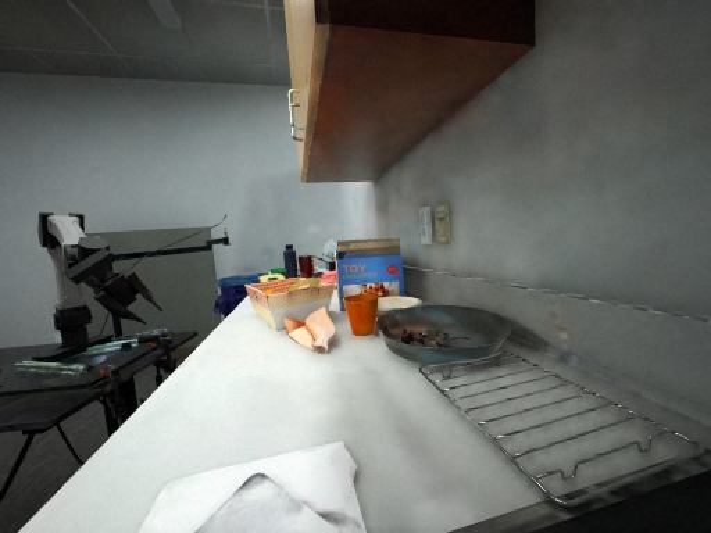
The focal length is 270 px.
Prompt: Check whether the distance from the camera to the dark grey round pan near (x=468, y=328) is below 0.4 meters. Answer yes or no.
Response: no

Prompt: Is the white paper near (x=340, y=462) more remote from the camera than the orange cup near (x=365, y=319)? Answer yes or no.
Response: no

Prompt: Which sits in front relative to the camera, the surface at (x=635, y=529) or the peach cloth near (x=311, y=332)?
Response: The surface at (x=635, y=529) is nearer.

Prompt: What's the camera depth reading for the surface at (x=689, y=160)?
Response: Close to 0.276 meters.

Prompt: depth of the surface at (x=636, y=125)
Response: About 0.314 meters.

Prompt: Could you check if the cabinet door near (x=315, y=43) is closer to the camera than 0.2 meters? Answer yes or no.
Response: no

